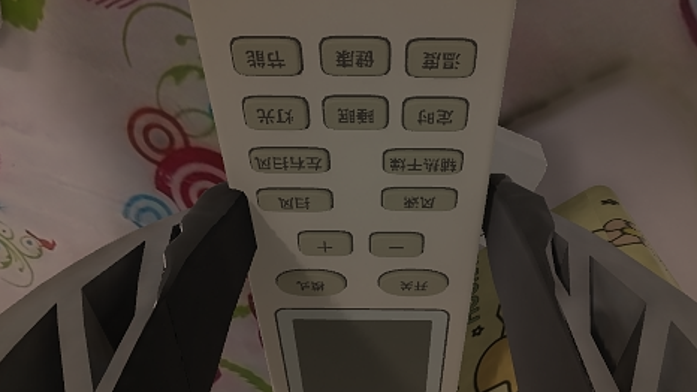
is point column 494, row 48 closer than 50 millimeters to the camera
No.

How far apart are the white air conditioner remote located at column 353, row 150 and point column 494, row 48 in real space, point to point?
The distance is about 26 millimeters.

From this vantage point, how far off is the white air conditioner remote located at column 353, row 150?
80 millimeters from the camera.

Estimate the distance between the camera and point column 121, row 243.
Roughly 75 millimeters.

What's the straight distance from point column 419, row 223 over to point column 121, row 243?
Around 47 millimeters.

What's the camera depth reading for point column 519, row 316?
Maybe 74 millimeters.

Point column 240, row 121 is less than 30 millimeters from camera, true?
No.

